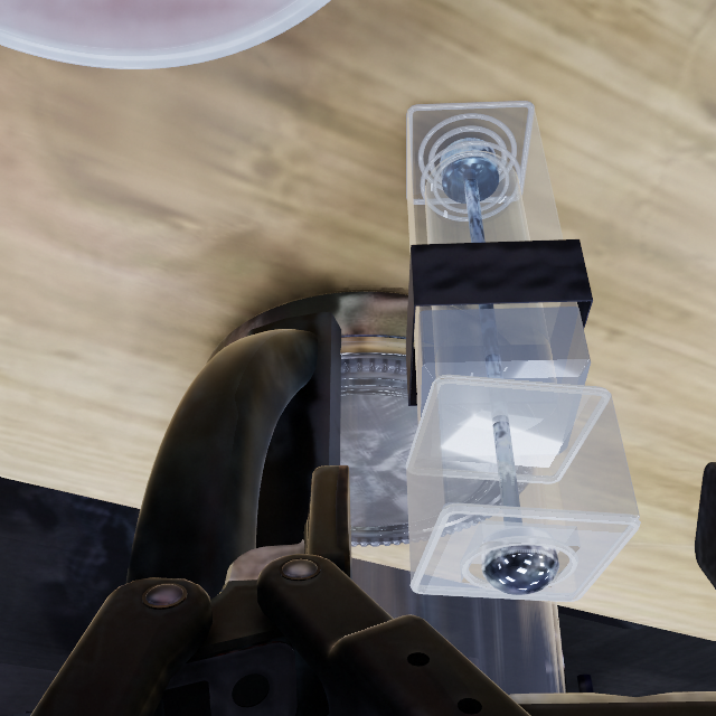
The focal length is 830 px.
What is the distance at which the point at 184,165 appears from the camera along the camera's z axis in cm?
29.3

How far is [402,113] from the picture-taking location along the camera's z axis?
0.906ft

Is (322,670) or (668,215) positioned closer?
(322,670)

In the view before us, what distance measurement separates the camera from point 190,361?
379 mm

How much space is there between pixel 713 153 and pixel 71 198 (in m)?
0.229

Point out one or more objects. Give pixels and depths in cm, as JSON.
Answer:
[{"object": "clear grinder", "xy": [508, 501], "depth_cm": 17.7}]

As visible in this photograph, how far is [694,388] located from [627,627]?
2.372 ft

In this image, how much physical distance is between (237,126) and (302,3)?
9.0 centimetres

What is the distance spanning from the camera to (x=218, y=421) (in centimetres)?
22.9

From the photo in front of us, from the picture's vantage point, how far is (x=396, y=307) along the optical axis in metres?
0.333

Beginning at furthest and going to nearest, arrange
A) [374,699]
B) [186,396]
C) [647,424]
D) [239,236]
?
[647,424] > [239,236] > [186,396] > [374,699]

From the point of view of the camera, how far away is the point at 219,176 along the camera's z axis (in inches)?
11.68

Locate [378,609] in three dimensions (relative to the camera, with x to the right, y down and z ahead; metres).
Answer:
(0.003, 0.033, 0.108)

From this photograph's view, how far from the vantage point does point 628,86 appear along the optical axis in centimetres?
26.8

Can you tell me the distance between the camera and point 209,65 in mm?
263

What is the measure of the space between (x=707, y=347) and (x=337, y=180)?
0.187m

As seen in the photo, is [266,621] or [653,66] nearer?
[266,621]

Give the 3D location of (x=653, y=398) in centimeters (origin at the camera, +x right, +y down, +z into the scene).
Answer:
(14.2, 2.0, 40.0)
